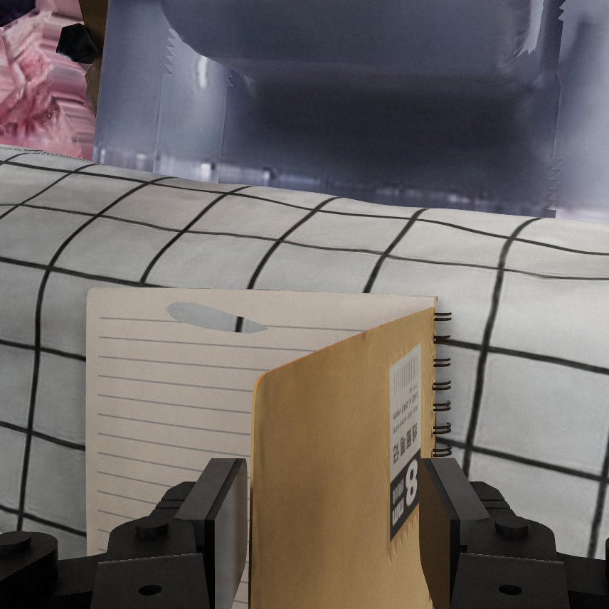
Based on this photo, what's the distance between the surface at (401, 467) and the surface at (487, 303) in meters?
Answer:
0.072
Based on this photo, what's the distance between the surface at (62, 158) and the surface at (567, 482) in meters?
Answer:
0.308
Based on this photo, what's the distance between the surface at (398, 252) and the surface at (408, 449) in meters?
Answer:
0.089
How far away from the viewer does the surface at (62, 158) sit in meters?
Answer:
0.423
